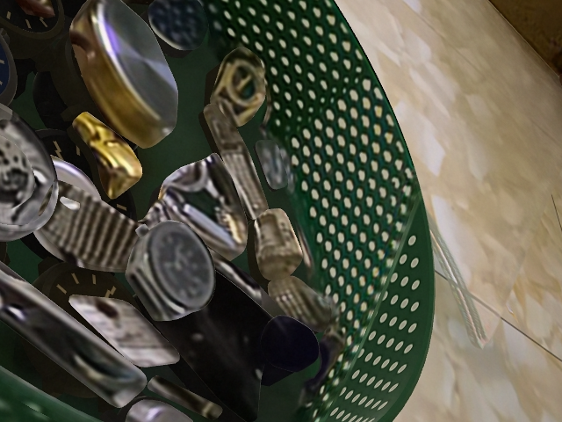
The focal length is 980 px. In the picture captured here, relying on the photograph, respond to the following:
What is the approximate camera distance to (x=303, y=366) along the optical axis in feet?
0.937

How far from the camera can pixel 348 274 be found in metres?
0.325

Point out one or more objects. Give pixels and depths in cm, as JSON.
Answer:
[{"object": "dark purple disc", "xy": [293, 342], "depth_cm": 28.8}, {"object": "flat silver bar", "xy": [85, 357], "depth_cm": 22.5}, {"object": "whitish flat rectangle", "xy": [141, 352], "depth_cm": 24.3}, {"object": "ribbed metal watch strap", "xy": [99, 236], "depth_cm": 24.7}]

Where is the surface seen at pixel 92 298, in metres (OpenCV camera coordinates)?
(-0.046, 0.021, 0.239)

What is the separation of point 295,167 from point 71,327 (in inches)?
5.85

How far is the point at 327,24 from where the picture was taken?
33.8cm

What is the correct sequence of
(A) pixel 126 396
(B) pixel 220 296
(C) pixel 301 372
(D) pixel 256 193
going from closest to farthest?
(A) pixel 126 396 → (B) pixel 220 296 → (C) pixel 301 372 → (D) pixel 256 193

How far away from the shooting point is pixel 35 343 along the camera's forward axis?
0.218 metres

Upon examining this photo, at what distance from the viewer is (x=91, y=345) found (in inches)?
9.00

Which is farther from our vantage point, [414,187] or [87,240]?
[414,187]

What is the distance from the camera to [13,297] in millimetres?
218

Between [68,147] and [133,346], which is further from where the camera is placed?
[68,147]

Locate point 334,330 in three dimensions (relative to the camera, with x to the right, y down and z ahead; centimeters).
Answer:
(1.7, 3.8, 31.7)

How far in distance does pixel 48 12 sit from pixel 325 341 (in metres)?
0.134

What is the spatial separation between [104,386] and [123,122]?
0.250 ft

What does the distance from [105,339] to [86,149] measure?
56 millimetres

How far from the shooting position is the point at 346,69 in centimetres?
33.7

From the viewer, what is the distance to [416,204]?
1.005 feet
